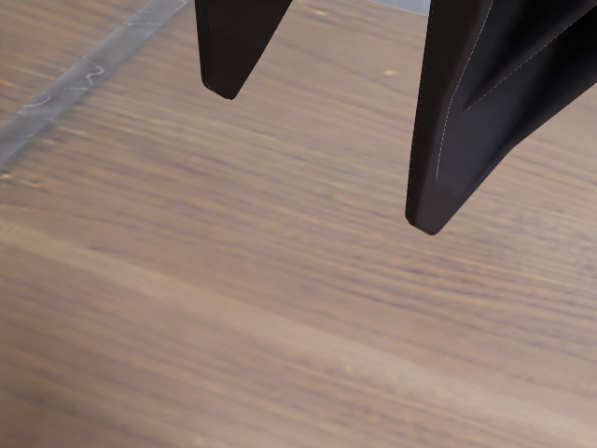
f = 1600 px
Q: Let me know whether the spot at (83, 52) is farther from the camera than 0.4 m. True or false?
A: True
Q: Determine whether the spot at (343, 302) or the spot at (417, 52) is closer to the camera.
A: The spot at (343, 302)
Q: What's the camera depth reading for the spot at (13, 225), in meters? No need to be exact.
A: 0.58 m
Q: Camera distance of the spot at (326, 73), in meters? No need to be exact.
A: 0.67 m
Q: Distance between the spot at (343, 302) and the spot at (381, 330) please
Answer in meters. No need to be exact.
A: 0.02 m
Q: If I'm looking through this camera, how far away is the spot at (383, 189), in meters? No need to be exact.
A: 0.60 m
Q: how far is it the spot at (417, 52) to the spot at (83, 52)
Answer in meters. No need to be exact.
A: 0.14 m
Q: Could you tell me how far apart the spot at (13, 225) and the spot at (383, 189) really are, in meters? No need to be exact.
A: 0.14 m
